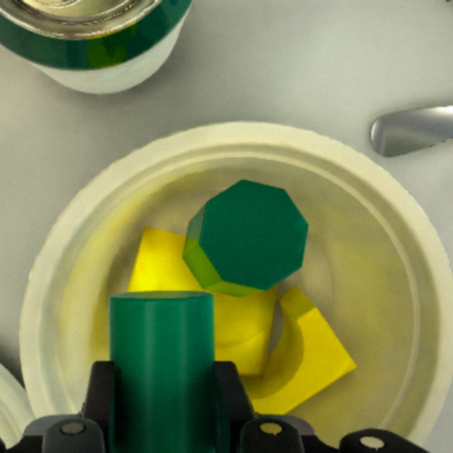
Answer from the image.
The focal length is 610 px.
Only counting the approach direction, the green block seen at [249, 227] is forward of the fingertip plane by 5.6 cm.
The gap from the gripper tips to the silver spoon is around 16.3 cm.
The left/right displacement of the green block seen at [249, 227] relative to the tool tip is 3.2 cm to the right.
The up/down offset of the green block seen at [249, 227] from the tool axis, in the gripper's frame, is 3.8 cm up.
